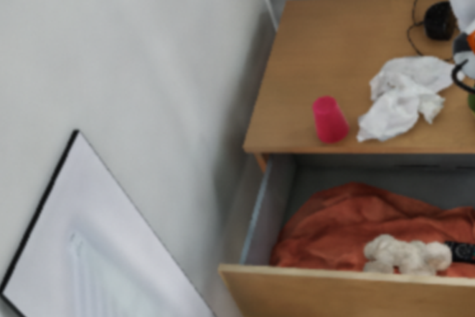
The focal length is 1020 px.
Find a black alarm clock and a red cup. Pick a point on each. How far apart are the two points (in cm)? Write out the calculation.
Black alarm clock: pixel (436, 18), depth ≈ 236.0 cm
Red cup: pixel (324, 113), depth ≈ 220.5 cm
Gap in the image plane ≈ 34.8 cm
Depth gap = 236.0 - 220.5 = 15.5 cm
Straight-line distance = √(gap in the image plane² + depth gap²) = √(34.8² + 15.5²) = 38.1 cm
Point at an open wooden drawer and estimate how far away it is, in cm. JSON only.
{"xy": [337, 299], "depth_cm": 215.9}
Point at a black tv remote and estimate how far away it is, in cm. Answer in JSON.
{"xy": [467, 250], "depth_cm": 221.7}
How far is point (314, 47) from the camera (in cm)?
247.1
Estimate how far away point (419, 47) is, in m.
2.38
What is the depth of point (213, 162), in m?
2.39
